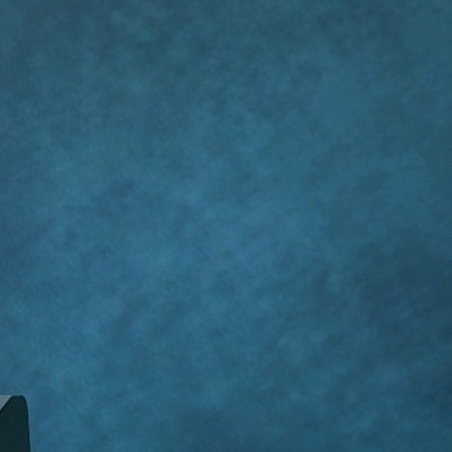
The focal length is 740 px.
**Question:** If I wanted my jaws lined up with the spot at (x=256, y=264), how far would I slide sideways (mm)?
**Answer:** Right 3mm

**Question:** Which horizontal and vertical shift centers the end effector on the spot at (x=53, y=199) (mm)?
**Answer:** Left 73mm and up 28mm

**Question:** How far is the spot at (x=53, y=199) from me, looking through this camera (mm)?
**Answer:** 277mm

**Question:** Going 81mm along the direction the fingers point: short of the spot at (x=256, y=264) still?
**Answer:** Yes

